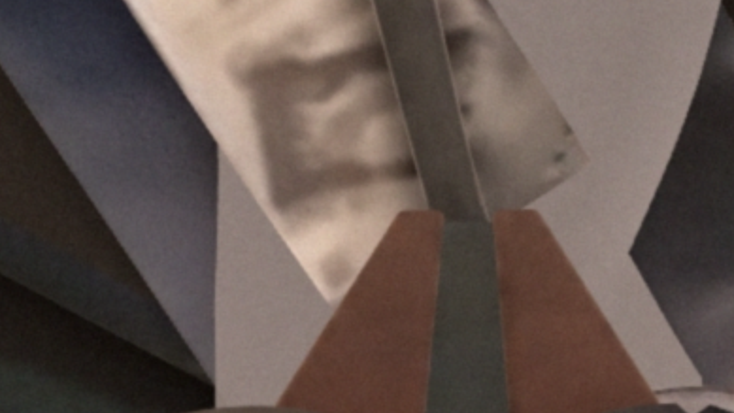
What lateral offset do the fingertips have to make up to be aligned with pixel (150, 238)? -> Left by 1.5 in.
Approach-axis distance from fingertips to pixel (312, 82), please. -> 1.3 in.
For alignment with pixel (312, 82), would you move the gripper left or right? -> Left.
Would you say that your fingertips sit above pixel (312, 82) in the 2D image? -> No.
